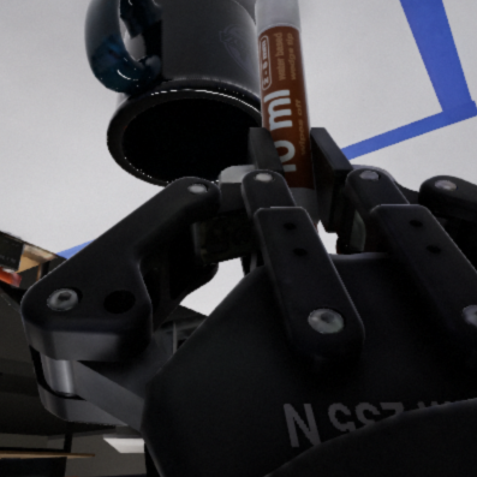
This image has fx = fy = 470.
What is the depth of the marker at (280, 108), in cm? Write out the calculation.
Physical span ≈ 1.6 cm
Edge pixels: (262, 110), (308, 105)
Span in pixels = √((308 - 262)² + (110 - 105)²) = 46 px
Distance = focal length × physical span / span in pixels = 470 × 1.6 / 46 = 16.3 cm
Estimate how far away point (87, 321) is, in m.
0.08
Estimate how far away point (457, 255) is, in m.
0.09
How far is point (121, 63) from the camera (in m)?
0.24
